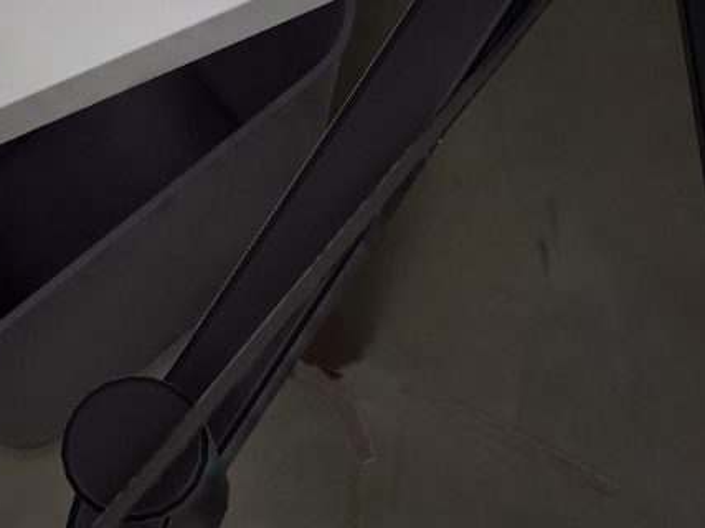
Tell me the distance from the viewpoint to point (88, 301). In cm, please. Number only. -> 119.7
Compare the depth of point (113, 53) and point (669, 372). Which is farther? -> point (669, 372)
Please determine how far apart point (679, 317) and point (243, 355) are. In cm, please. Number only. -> 107.9
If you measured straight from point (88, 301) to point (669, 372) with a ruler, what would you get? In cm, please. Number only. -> 46.4
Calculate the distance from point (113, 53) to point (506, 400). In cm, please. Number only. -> 76.4
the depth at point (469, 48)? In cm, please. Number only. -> 50.4
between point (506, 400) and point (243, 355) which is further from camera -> point (506, 400)
